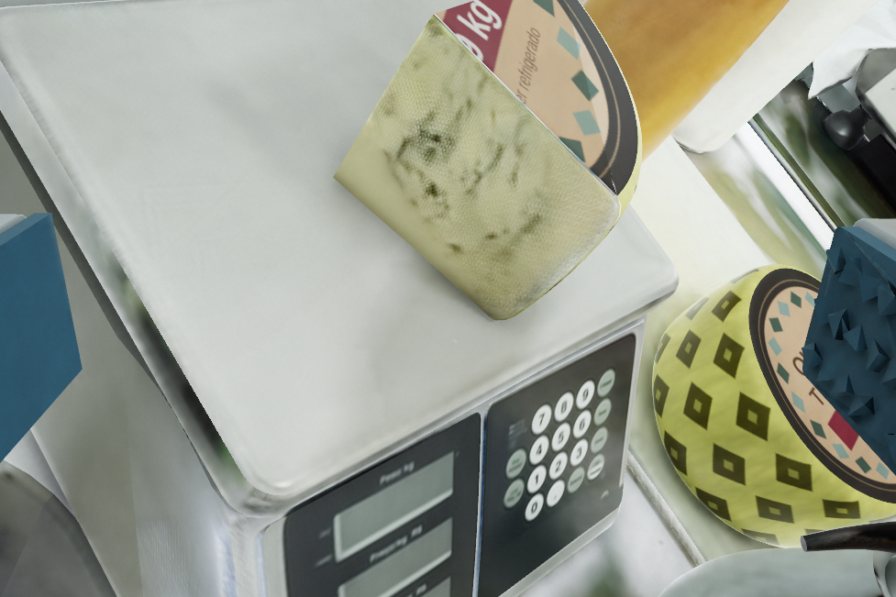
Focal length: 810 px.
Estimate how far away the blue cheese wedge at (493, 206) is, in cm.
32.7
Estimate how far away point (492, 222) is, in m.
0.332
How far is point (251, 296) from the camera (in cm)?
31.1
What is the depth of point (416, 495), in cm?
36.5
